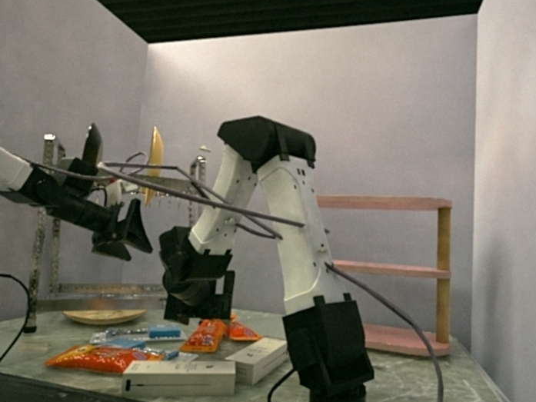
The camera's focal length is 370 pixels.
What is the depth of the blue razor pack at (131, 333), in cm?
81.4
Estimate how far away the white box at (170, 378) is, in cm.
54.2
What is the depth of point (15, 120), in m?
0.982
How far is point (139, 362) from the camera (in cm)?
59.4
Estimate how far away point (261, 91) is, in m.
1.353
